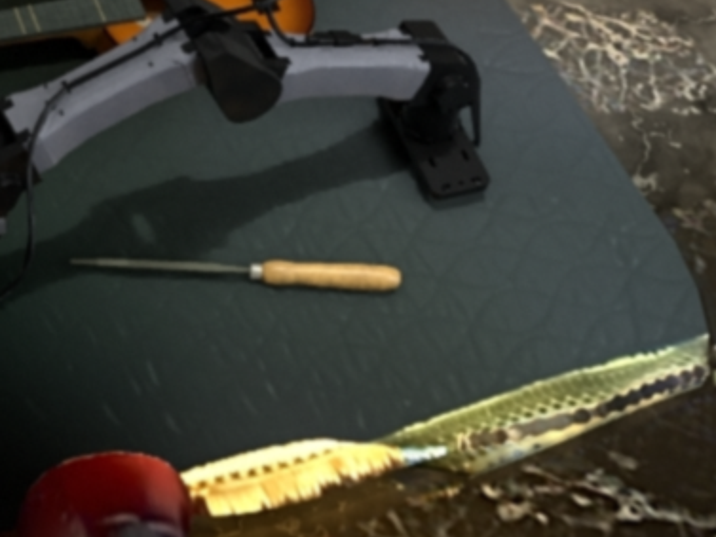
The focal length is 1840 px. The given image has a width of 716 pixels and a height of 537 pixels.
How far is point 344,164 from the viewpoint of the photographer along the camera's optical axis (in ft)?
6.65

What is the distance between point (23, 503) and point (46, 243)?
34.3cm

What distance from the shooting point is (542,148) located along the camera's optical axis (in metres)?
2.08

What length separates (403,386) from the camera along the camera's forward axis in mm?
1865

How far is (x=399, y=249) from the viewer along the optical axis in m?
1.97

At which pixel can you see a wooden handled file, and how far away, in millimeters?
(293, 272), 1903 millimeters

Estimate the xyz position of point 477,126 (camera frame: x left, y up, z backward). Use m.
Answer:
(-0.133, 0.158, -2.045)

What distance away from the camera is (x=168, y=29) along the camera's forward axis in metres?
1.71

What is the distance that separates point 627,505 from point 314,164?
1.680 ft

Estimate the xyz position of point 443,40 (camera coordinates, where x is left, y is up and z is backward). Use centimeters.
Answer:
(-9.0, 23.9, -193.1)

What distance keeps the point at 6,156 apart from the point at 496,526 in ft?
1.92

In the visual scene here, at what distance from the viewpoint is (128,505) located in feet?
5.49

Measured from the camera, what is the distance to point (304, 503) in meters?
1.77

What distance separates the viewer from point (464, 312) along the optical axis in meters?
1.93
